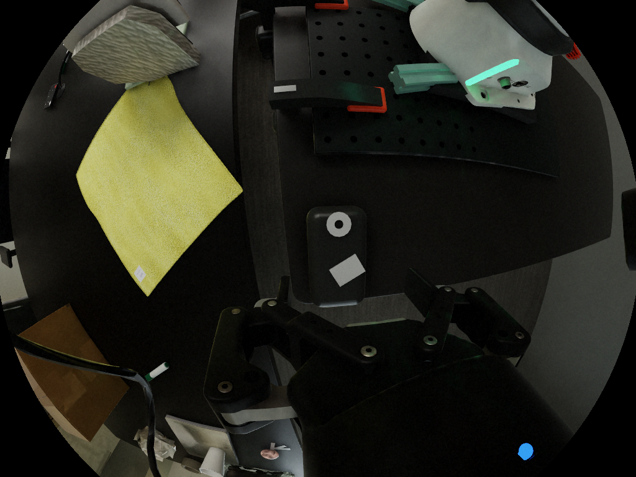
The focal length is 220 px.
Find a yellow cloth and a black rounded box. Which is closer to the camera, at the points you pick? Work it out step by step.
Yellow cloth: pixel (161, 180), depth ≈ 31.7 cm
Black rounded box: pixel (331, 266), depth ≈ 20.1 cm
Comparison: 20.1 < 31.7
Closer to the camera: black rounded box
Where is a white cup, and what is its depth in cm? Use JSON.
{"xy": [217, 458], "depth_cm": 41.2}
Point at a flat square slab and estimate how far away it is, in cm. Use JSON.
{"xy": [197, 441], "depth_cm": 44.9}
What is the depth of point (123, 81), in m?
0.228
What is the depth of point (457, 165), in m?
0.222
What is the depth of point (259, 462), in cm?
50.4
